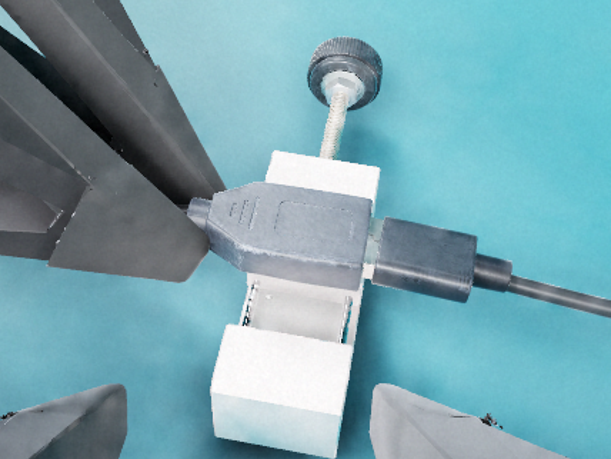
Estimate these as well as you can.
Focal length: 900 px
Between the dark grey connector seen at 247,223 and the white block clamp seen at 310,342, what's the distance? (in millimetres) 26
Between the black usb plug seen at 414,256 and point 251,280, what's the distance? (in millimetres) 42
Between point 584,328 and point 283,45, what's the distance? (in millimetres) 116
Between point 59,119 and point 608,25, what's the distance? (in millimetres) 187
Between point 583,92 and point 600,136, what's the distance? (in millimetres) 17
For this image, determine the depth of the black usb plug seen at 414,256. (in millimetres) 167
